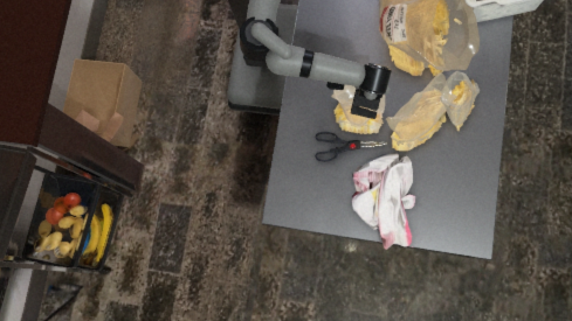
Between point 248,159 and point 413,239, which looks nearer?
point 413,239

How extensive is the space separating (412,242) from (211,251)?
114.6cm

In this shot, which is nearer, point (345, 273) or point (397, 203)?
point (397, 203)

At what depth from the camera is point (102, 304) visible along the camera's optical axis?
256.3 cm

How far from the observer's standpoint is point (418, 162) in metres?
1.716

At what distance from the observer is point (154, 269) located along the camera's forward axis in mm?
2577

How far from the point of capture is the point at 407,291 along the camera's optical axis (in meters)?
2.464

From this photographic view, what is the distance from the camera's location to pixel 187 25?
2821 mm

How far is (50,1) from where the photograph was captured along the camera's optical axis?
1.788 m

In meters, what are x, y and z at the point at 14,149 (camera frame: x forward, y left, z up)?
(1.789, 0.839, 0.032)

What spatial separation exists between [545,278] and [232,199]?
1.342 meters

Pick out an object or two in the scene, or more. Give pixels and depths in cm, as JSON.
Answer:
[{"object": "black kitchen scissors", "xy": [353, 145], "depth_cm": 173.0}, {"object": "white cloth", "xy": [372, 199], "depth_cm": 167.0}]

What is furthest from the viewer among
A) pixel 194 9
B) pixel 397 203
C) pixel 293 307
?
pixel 194 9

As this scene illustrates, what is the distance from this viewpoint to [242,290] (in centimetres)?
252.4

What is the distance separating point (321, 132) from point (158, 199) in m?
1.154

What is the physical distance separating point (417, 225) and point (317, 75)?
0.588 meters

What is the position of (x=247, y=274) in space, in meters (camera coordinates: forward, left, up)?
(2.536, 0.168, -0.495)

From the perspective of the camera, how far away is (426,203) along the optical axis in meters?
1.688
